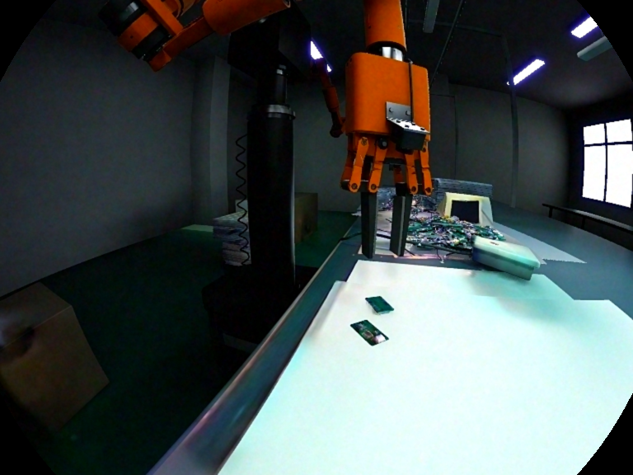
1. Which is the more distant of the small green board at column 365, row 332 and point column 487, row 193?
point column 487, row 193
2. Find out if the cardboard box at column 82, row 369 is farther than 42 centimetres from the camera
(Y/N)
Y
3. Please tell me the depth of the short board at column 382, row 304 as seen from the camera. A rough figure will do. Write numbers in words.
twenty-two centimetres
4. Looking at this photo, is point column 253, row 157 or point column 508, row 65 farther from where the picture was taken?
point column 508, row 65
